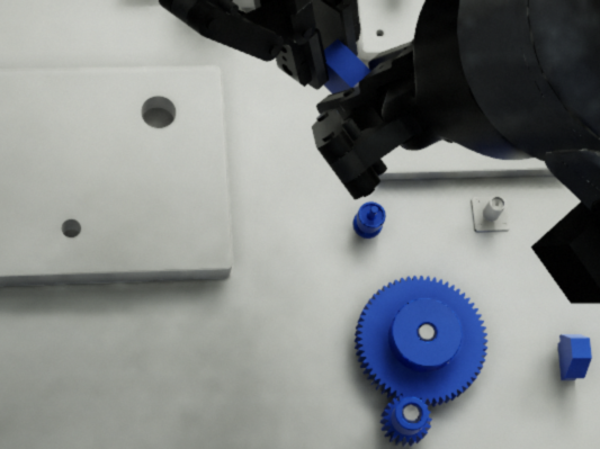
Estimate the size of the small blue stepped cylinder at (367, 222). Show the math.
Real span ≈ 1.8 cm
Edges: (361, 236), (377, 203)
Span in pixels = sqrt((377 - 361)^2 + (236 - 203)^2) = 37 px
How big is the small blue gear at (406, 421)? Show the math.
Real span ≈ 2.2 cm
Edges: (388, 403), (423, 438)
Span in pixels = sqrt((423 - 388)^2 + (438 - 403)^2) = 49 px
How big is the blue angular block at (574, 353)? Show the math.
Real span ≈ 2.1 cm
Edges: (573, 334), (577, 377)
Span in pixels = sqrt((577 - 573)^2 + (377 - 334)^2) = 43 px
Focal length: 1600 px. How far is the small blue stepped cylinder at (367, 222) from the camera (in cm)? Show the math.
Distance from the camera = focal length * real span / span in pixels = 1600 * 1.8 / 37 = 77.8 cm
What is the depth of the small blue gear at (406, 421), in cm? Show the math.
Distance from the camera = focal length * real span / span in pixels = 1600 * 2.2 / 49 = 71.8 cm
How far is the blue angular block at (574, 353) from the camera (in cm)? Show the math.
Distance from the camera = focal length * real span / span in pixels = 1600 * 2.1 / 43 = 78.1 cm
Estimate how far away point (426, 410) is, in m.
0.729
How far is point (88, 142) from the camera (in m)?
0.766
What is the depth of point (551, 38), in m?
0.465
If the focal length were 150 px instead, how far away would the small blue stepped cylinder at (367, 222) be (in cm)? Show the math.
Distance from the camera = focal length * real span / span in pixels = 150 * 1.8 / 37 = 7.3 cm
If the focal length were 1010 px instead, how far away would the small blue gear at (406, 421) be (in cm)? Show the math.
Distance from the camera = focal length * real span / span in pixels = 1010 * 2.2 / 49 = 45.3 cm
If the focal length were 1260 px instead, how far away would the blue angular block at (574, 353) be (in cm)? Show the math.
Distance from the camera = focal length * real span / span in pixels = 1260 * 2.1 / 43 = 61.5 cm
